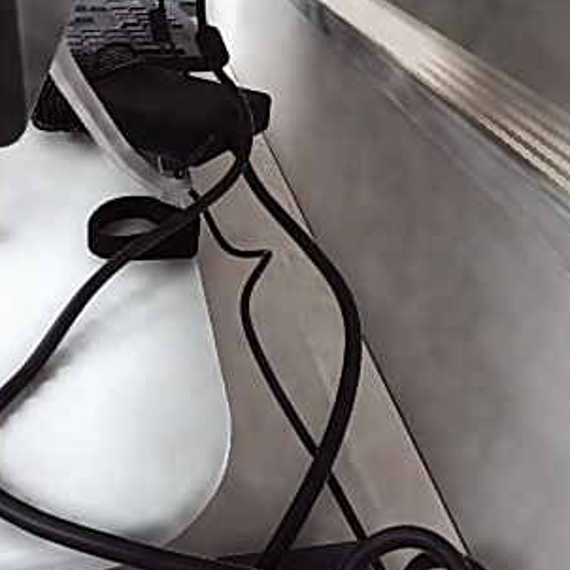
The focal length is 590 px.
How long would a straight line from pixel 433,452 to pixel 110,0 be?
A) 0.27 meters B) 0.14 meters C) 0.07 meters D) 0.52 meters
D)
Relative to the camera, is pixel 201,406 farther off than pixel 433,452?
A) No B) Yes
A)
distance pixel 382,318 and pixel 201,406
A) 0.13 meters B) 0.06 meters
A)
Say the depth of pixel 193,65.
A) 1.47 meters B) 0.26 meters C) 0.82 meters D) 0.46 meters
D)
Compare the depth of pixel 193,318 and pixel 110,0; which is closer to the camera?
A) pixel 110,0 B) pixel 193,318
B)
